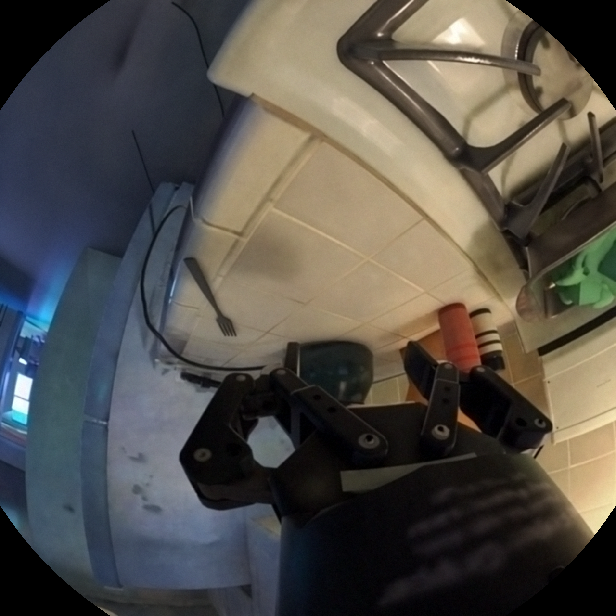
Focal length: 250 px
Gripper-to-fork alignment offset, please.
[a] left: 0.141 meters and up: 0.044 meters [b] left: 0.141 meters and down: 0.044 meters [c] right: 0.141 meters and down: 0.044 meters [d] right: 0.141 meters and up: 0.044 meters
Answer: [a] left: 0.141 meters and up: 0.044 meters
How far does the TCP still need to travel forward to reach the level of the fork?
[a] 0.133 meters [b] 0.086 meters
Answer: [b] 0.086 meters
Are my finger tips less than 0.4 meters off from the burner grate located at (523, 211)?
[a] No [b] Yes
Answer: [b] Yes
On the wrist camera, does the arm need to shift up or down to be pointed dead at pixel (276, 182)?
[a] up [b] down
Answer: [a] up
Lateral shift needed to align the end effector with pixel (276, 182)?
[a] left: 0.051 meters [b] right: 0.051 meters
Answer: [a] left: 0.051 meters
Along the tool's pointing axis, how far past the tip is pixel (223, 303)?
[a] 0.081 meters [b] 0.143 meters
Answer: [b] 0.143 meters
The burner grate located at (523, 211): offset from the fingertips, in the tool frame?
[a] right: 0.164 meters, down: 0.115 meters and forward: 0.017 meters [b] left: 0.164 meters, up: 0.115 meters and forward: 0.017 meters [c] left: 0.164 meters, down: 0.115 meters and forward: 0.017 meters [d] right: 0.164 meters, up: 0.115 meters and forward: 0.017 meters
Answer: [d] right: 0.164 meters, up: 0.115 meters and forward: 0.017 meters
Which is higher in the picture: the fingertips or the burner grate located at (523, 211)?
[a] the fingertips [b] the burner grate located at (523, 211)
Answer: [b] the burner grate located at (523, 211)
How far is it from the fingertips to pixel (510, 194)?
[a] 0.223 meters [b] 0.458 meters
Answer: [a] 0.223 meters
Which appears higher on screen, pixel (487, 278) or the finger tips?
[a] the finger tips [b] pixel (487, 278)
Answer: [b] pixel (487, 278)
